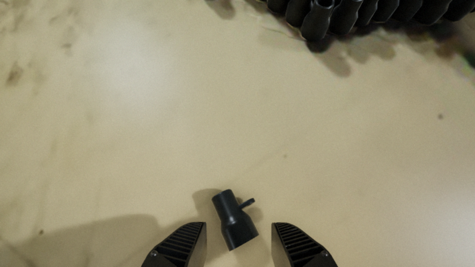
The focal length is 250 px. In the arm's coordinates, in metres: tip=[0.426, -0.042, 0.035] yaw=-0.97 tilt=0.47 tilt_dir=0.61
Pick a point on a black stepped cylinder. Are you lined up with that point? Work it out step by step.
Black stepped cylinder: at (232, 230)
Where the gripper would land: (238, 232)
Offset right in the picture ≈ -0.005 m
Offset up in the picture ≈ 0.002 m
Picture right, in the arm's axes = (cos(yaw), sin(yaw)) = (cos(-0.97), sin(-0.97)) = (0.565, -0.825)
Picture up, in the arm's axes = (-sin(yaw), cos(yaw)) = (0.825, 0.565)
Move = offset right × picture right + offset up × picture up = -0.005 × (0.565, -0.825) + 0.002 × (0.825, 0.565) = (-0.001, 0.005) m
Target = tip + move = (0.426, -0.042) + (-0.001, 0.005) = (0.425, -0.037) m
Length of the move = √((-0.001)² + 0.005²) = 0.005 m
Lined up (within 0.02 m)? 0.005 < 0.02, so yes
